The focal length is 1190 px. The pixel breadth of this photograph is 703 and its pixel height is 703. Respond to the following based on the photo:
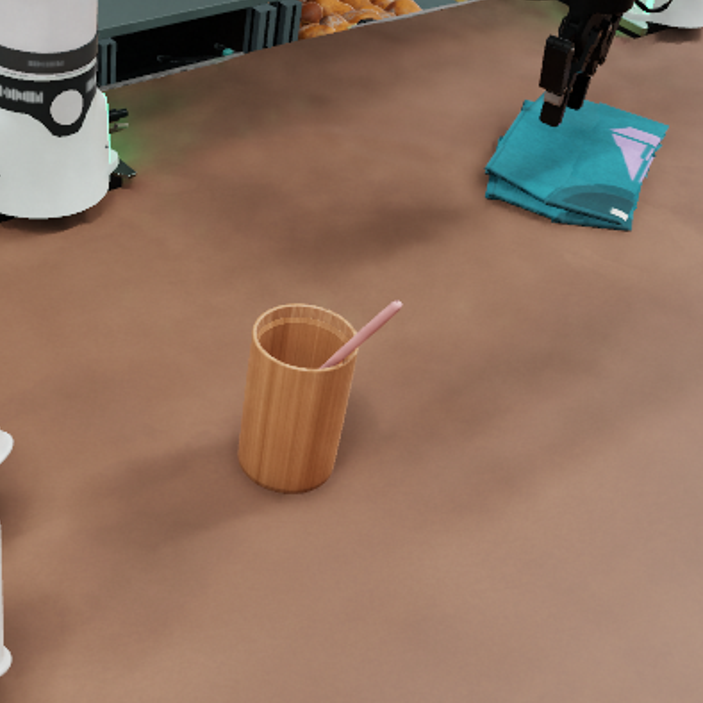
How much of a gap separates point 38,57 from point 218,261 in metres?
0.255

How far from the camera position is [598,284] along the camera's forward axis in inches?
48.58

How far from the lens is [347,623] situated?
84.2cm

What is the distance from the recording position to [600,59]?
1253 mm

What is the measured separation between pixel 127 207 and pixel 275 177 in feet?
0.582

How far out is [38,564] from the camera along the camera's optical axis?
838mm

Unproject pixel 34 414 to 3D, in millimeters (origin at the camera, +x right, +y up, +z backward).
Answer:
(-258, -52, -957)

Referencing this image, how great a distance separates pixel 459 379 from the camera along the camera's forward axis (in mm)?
1078

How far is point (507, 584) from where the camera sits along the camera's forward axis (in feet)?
2.937

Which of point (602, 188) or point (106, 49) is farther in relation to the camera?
point (106, 49)

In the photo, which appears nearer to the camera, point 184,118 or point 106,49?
point 184,118

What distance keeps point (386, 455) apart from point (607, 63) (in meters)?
0.901

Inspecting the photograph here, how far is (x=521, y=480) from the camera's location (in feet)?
3.235

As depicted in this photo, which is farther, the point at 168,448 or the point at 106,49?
the point at 106,49

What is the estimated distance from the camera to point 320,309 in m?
0.912

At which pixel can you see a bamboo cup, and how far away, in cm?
[293, 421], 88.2 cm

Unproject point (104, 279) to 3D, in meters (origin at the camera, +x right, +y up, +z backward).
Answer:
(-0.233, 0.068, -1.114)

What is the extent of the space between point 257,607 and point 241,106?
754 mm
